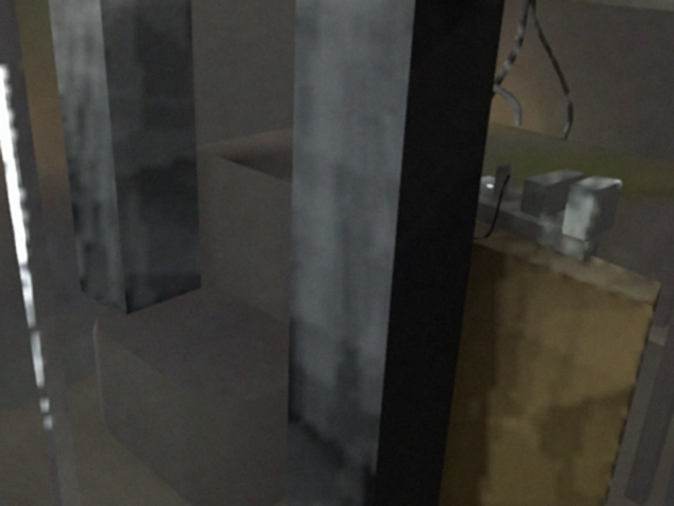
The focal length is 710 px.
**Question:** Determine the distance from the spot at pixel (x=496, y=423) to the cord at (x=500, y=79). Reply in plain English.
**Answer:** Roughly 16.6 inches.

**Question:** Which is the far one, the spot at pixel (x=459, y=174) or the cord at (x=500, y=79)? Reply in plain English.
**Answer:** The cord at (x=500, y=79), I'd say.

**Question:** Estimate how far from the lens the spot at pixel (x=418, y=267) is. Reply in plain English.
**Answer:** About 27.9 inches from the camera.

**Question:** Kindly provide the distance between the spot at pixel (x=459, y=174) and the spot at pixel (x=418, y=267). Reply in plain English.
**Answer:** About 4.0 inches.

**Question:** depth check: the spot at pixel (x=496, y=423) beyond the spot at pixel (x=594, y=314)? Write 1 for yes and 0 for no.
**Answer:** 1

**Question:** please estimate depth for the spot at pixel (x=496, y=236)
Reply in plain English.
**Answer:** I'd say 32.6 inches.

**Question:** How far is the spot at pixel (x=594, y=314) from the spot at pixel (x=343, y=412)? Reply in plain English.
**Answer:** ~11.2 inches

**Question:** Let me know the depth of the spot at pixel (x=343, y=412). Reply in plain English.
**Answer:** 30.9 inches, roughly.

